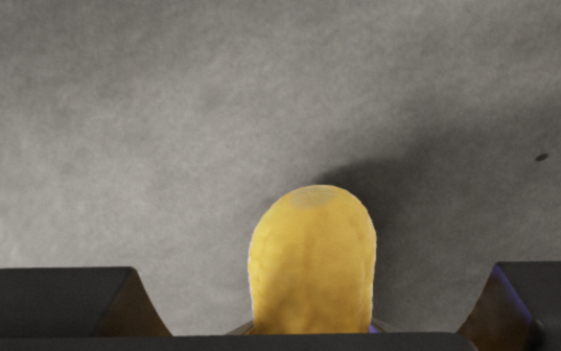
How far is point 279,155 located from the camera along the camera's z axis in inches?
6.40

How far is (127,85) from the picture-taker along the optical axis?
160 millimetres

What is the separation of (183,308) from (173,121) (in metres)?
0.080

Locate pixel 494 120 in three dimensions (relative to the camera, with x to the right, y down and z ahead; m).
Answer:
(0.082, -0.021, 0.152)

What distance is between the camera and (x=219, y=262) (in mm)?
176

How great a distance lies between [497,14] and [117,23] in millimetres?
137

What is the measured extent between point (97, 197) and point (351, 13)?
122mm

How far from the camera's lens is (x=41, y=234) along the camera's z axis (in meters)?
0.178

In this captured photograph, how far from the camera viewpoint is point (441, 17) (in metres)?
0.145

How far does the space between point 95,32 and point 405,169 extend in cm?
12.6

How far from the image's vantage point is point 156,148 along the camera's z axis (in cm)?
16.6

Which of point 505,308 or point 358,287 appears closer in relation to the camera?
point 505,308

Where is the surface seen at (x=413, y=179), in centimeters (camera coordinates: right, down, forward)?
(5.3, 0.1, 16.1)

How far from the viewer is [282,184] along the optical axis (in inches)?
6.51

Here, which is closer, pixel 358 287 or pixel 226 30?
pixel 358 287

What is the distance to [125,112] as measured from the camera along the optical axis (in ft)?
0.534

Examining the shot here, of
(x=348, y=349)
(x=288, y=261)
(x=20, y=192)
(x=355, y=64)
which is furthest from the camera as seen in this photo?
(x=20, y=192)

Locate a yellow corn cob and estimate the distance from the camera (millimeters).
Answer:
(308, 248), 119 millimeters
